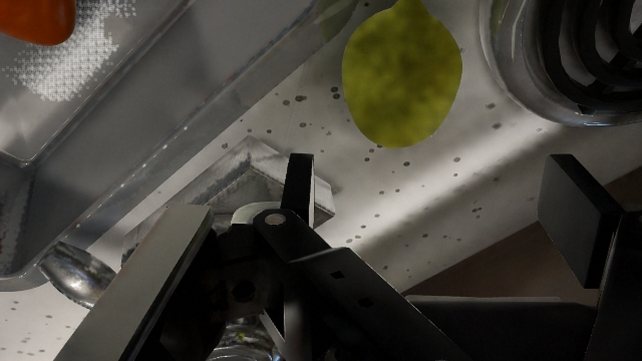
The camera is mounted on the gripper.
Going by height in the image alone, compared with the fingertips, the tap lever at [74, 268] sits lower.
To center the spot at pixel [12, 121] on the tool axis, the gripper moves 0.197 m left and 0.030 m down.
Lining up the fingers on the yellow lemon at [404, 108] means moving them 0.006 m left and 0.017 m up.
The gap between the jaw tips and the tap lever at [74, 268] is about 0.153 m.
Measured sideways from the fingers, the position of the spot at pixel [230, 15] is 0.070 m left.
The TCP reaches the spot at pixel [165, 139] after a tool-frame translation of 0.095 m left, 0.011 m down and 0.046 m forward.
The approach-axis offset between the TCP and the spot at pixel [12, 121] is 0.113 m.
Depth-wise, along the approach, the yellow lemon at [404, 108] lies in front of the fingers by 0.007 m.
